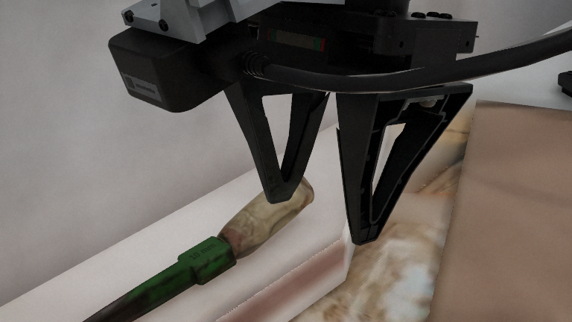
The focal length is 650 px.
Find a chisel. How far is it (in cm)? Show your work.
Pixel: (214, 263)
Edge pixels: (192, 247), (214, 278)
Size in the image = √((214 - 192)² + (278 - 247)²) = 38 px
Real size ≈ 2.5 cm
Distance from the camera = focal length × real size / size in the image = 650 × 2.5 / 38 = 42.8 cm
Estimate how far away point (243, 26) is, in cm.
23.7
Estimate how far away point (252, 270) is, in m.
0.43
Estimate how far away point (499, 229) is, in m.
0.47
